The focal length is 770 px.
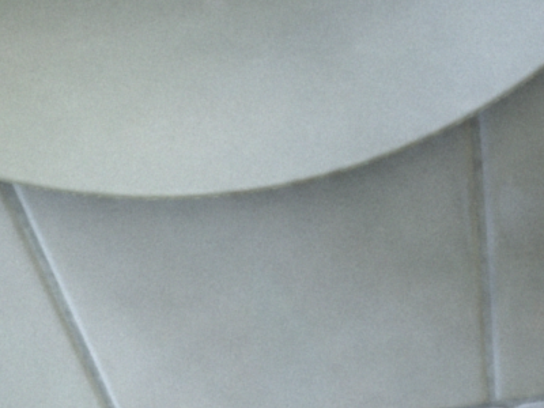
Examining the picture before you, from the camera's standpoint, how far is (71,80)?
5.98 inches

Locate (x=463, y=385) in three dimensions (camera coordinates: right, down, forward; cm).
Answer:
(5.6, 5.3, 22.4)

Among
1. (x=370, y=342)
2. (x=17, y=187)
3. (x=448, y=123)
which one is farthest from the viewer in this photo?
(x=370, y=342)

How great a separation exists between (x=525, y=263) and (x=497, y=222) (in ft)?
0.053

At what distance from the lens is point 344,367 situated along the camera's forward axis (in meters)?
0.220

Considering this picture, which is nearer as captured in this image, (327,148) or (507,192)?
(327,148)

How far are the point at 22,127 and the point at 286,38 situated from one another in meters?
0.054

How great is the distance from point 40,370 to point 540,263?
0.462 feet

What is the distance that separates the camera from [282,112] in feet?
0.496

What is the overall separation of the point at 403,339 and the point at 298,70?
0.314 feet

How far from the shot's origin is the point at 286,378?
222mm

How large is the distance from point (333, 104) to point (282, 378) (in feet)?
0.332

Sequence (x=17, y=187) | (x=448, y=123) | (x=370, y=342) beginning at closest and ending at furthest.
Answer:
(x=448, y=123) → (x=17, y=187) → (x=370, y=342)

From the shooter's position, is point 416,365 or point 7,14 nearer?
point 7,14

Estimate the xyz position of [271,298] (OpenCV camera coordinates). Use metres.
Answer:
(0.000, 0.025, 0.206)

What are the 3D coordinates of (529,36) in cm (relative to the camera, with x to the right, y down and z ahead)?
(4.7, -3.1, 13.7)

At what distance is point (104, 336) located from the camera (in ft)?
0.699

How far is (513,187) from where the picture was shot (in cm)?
18.7

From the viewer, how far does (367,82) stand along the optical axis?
14.8cm

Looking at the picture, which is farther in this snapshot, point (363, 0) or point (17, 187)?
point (17, 187)

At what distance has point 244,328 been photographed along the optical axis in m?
0.212

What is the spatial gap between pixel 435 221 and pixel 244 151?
0.064 meters

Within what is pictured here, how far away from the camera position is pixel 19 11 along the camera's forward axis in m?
0.150
